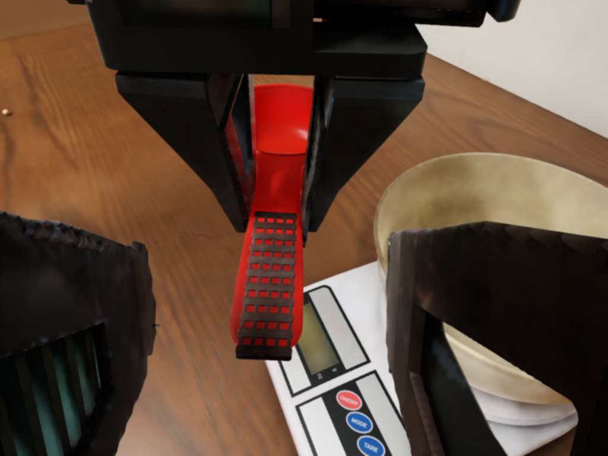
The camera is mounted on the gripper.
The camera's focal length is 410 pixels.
If you stretched a string from pixel (398, 387) straight to pixel (425, 181), how long would it be?
=> 23.5 cm
Who's farther from the camera here, pixel (398, 387) or pixel (108, 81)?
=> pixel (108, 81)
Please tell me the depth of pixel (483, 49) as seen from the camera.
=> 57.5 cm
Find the depth of pixel (436, 348).
=> 7.2 cm
distance from camera to pixel (425, 181)?
=> 28.6 cm
Give me the depth of pixel (455, 375).
=> 6.8 cm
Work out how far pixel (14, 202) is from the camera's viewpoint.
=> 40.5 cm
